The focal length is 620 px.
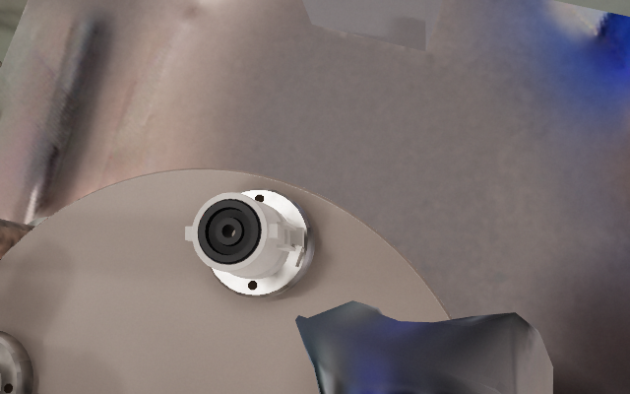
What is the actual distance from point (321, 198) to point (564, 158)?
0.199m

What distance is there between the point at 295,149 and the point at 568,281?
210 mm

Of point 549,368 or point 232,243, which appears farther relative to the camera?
point 232,243

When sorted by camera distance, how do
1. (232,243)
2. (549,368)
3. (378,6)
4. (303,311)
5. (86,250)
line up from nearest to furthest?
1. (549,368)
2. (232,243)
3. (303,311)
4. (86,250)
5. (378,6)

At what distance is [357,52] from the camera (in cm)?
46.6

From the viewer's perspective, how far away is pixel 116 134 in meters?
0.489

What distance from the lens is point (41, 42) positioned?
51.6 cm

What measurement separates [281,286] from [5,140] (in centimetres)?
32.2

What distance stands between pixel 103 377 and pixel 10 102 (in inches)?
11.37

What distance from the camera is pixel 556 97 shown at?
43.4 centimetres

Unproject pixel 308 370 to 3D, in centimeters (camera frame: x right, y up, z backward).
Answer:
(-0.3, -8.6, -30.9)

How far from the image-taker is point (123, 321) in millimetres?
330

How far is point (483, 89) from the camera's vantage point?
0.444 m

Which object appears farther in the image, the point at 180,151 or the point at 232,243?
the point at 180,151

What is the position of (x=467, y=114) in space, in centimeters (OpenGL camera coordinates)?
(10.9, 5.9, -44.3)

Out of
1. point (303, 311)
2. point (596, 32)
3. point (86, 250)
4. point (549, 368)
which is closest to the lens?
point (549, 368)

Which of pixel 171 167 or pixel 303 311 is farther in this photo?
pixel 171 167

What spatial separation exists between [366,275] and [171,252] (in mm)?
105

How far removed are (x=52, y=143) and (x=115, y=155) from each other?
56 millimetres

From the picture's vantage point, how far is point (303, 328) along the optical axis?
21.1cm

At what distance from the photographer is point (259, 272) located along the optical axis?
0.291 m

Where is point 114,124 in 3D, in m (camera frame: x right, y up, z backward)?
(-0.158, 0.057, -0.491)

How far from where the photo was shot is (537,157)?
1.409ft
